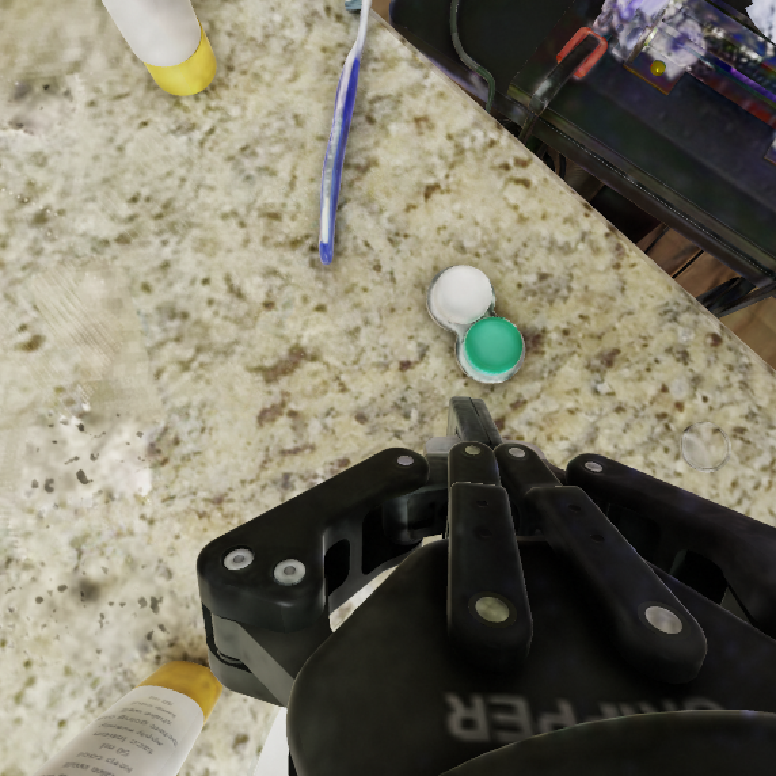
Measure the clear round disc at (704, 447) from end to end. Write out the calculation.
Actual size: about 2.8 cm
Opposite edges: (680, 447), (731, 447)
Size in pixels = 731 - 680 = 51 px
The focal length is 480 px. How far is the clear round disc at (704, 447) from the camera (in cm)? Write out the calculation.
Depth = focal length * actual size / size in pixels = 480 * 2.8 / 51 = 26.4 cm
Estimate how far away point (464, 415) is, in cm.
15.0
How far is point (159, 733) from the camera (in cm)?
17.8
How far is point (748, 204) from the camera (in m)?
0.383
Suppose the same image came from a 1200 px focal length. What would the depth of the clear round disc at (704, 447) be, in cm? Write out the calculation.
Depth = focal length * actual size / size in pixels = 1200 * 2.8 / 51 = 65.9 cm
